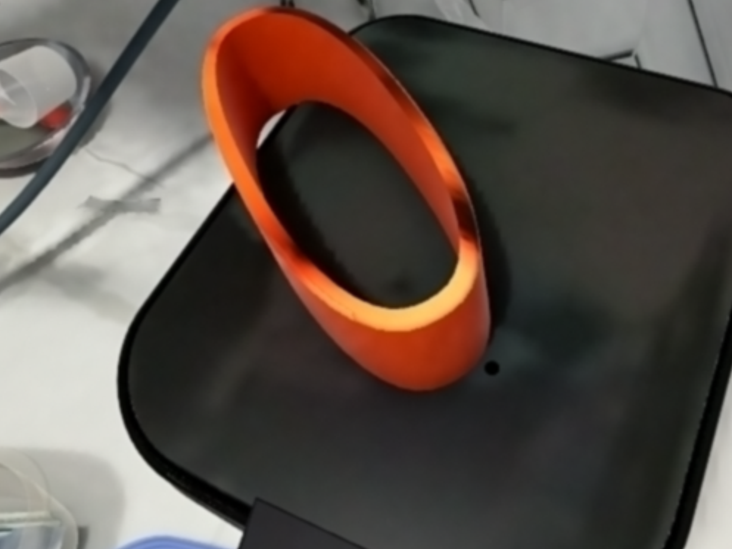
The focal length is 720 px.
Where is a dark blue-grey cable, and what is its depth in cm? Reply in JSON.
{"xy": [71, 143], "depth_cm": 43.5}
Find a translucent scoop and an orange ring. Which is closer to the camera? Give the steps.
Translucent scoop: at (19, 89), depth ≈ 56.8 cm
Orange ring: at (442, 345), depth ≈ 14.6 cm
Comparison: 14.6 < 56.8
Answer: orange ring
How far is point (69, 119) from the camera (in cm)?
53.1
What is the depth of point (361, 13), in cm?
61.0
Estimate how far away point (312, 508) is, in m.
0.150
